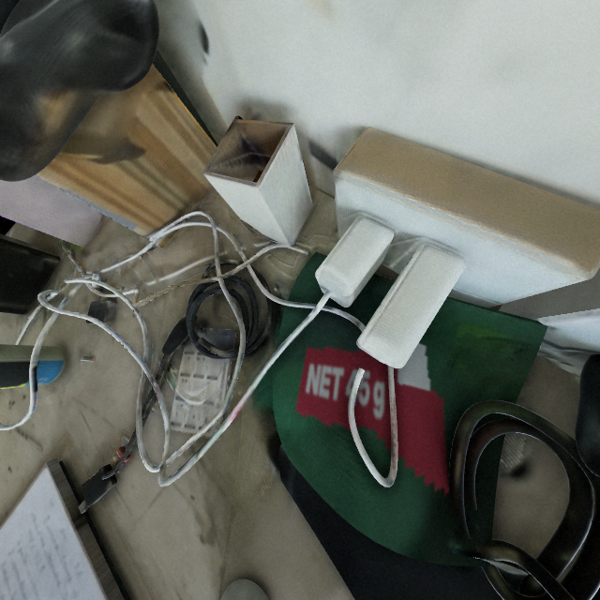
Operator: Out of the surface at (427, 196) and the small open carton near (257, 191), which one is the farther away?
Robot: The small open carton near (257, 191) lies farther out.
Operator: Please compute the straight-line distance between the small white charger near (352, 254) and the small open carton near (257, 191). Report lengths in cm. A rough figure will do.
Robot: Looks like 7 cm.
Operator: Estimate the camera's range to the surface at (305, 277). Report lengths in cm. A rough figure will do.
Robot: The depth is 17 cm.
